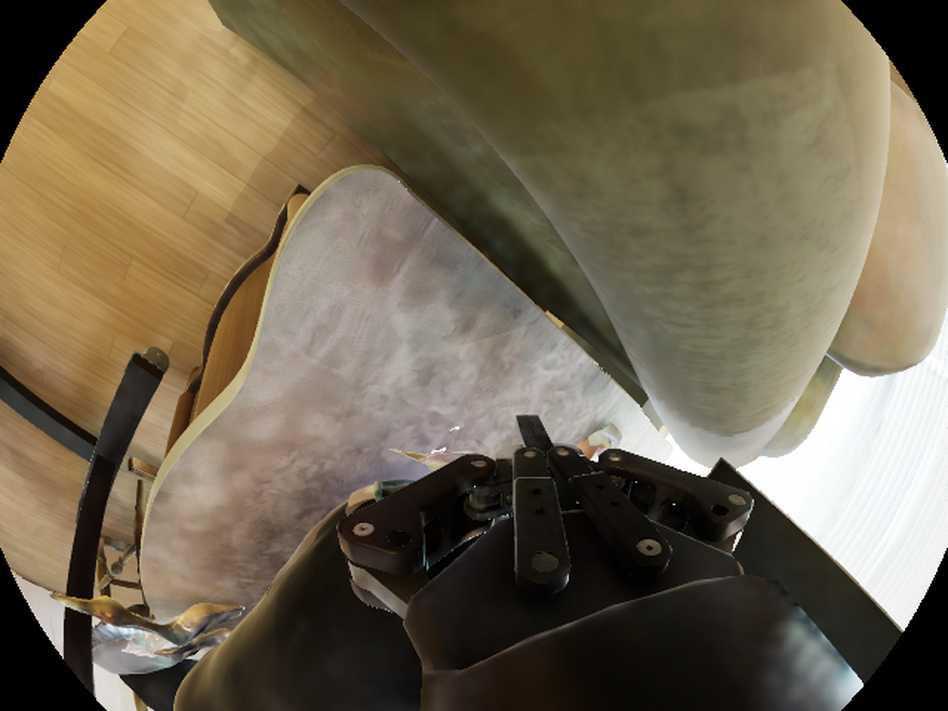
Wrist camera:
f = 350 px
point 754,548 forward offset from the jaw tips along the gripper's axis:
2 centimetres
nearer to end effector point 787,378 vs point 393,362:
point 393,362
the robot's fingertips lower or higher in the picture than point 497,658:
higher
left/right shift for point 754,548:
25 centimetres to the right
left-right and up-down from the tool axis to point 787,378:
19 centimetres to the right, then 2 centimetres up
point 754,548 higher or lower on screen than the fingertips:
lower
